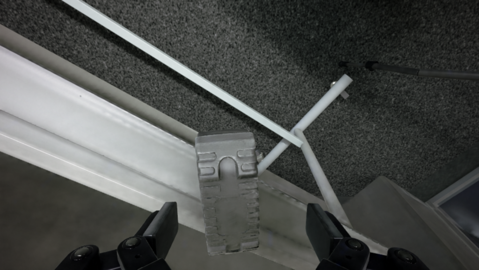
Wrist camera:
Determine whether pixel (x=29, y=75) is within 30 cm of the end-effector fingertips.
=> Yes.
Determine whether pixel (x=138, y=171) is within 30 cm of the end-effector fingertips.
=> Yes.
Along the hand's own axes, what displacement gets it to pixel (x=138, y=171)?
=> Left 12.2 cm, down 1.2 cm, forward 10.3 cm.
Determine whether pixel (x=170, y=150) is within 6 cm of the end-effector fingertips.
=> No.
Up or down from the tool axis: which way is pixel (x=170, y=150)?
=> Up.
